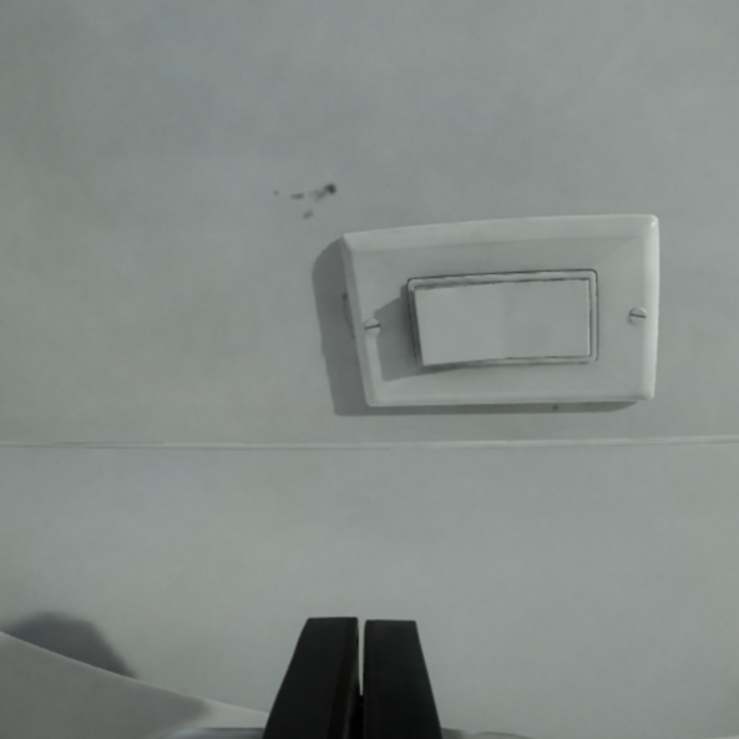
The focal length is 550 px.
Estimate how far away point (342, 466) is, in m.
0.224
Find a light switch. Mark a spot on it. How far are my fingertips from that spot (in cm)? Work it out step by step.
Where the fingertips would meet: at (362, 684), depth ≈ 7.1 cm
Light switch: at (547, 325), depth ≈ 18.3 cm
Forward = object depth − fingertip depth = 18.3 − 7.1 = 11.2 cm
Right of the fingertips ≈ 6.2 cm
Down from the fingertips ≈ -7.0 cm
Straight-line distance = √(forward² + right² + down²) = √(11.2² + 6.2² + (-7.0)²) = 14.6 cm
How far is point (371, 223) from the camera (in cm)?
19.1
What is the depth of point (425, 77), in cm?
16.1
